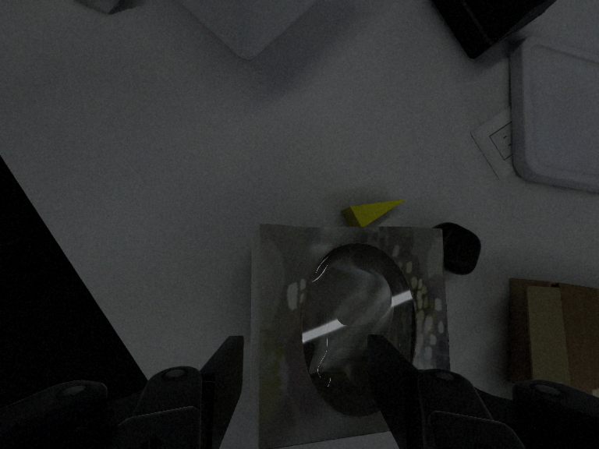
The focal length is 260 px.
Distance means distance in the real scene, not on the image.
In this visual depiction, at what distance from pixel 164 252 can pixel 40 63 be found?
21.8cm

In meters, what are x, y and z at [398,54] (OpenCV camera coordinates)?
(0.127, -0.218, 0.329)

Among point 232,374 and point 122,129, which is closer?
point 232,374

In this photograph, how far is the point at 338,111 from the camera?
0.303 m

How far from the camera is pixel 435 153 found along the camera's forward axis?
32.2cm

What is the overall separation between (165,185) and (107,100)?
0.337 ft

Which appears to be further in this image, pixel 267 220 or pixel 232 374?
pixel 267 220

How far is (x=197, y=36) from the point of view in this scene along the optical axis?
28.1 centimetres

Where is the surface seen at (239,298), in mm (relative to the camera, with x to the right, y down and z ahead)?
(-60, 75, 258)

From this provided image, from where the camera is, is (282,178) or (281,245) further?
(282,178)

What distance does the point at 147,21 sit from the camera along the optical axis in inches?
10.73

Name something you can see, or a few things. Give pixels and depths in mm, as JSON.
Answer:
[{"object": "yellow block", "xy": [358, 214], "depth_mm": 262}]

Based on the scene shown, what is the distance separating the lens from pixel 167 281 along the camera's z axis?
24.7 cm

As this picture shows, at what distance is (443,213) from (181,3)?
382 mm

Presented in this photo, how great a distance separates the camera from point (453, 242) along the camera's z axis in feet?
0.844

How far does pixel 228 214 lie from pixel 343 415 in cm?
19.6

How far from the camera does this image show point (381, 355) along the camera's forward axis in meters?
0.087

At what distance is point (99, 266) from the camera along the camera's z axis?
0.780 ft
